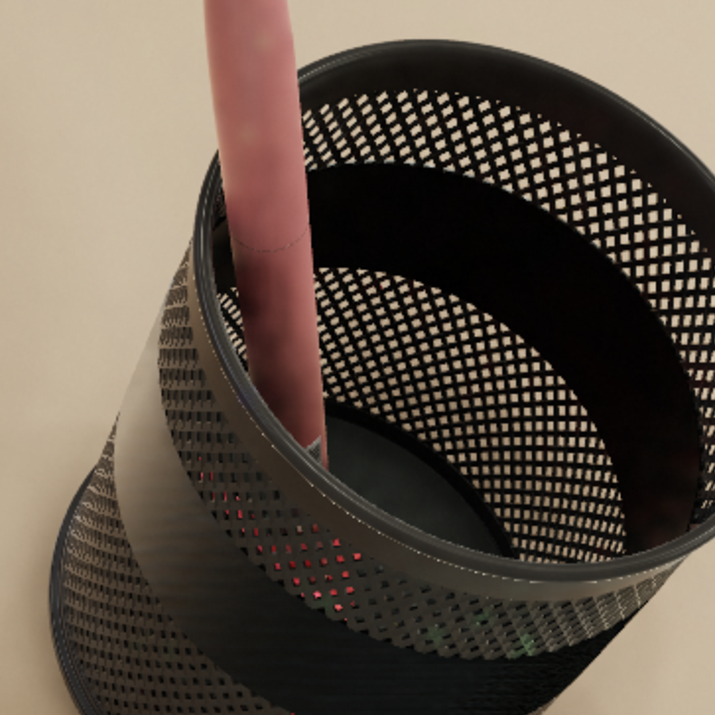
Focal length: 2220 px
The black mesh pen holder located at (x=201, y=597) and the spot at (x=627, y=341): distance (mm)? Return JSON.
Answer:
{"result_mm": 79}
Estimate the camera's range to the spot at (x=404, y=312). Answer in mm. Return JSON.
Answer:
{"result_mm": 358}
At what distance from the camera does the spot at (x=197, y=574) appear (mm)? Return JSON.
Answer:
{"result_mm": 295}
